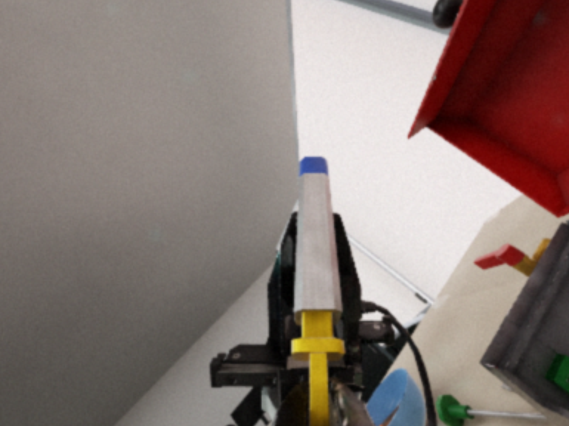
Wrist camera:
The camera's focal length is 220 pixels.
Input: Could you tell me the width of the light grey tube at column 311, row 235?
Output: 0.6 inches.
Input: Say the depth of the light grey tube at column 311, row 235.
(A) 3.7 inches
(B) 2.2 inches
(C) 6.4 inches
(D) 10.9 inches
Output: A
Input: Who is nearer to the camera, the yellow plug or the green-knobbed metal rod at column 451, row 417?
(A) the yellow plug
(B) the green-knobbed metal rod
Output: A
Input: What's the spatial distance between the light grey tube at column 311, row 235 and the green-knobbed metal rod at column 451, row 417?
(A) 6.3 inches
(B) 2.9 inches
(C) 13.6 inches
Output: C
